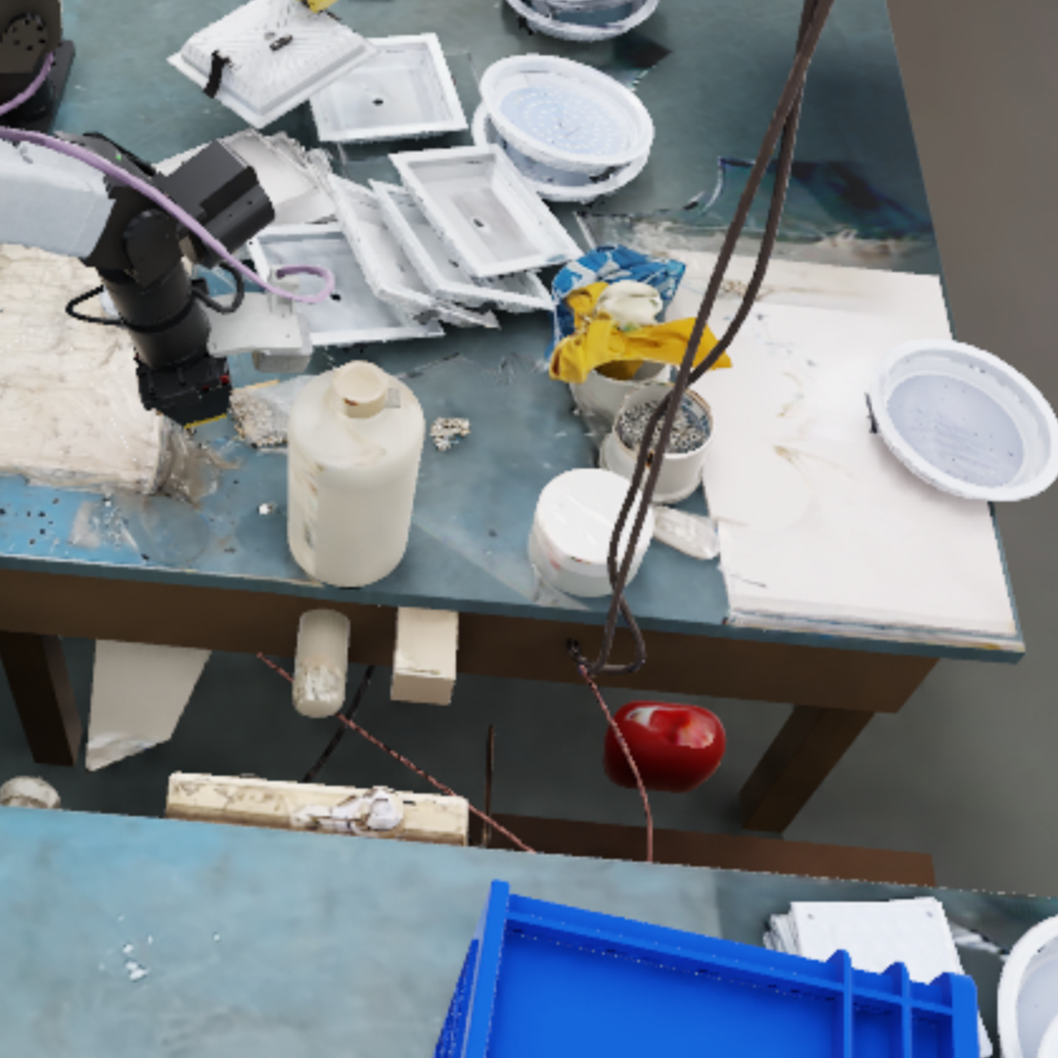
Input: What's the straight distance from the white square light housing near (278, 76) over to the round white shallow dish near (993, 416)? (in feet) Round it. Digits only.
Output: 2
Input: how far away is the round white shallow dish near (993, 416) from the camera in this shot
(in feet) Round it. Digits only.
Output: 4
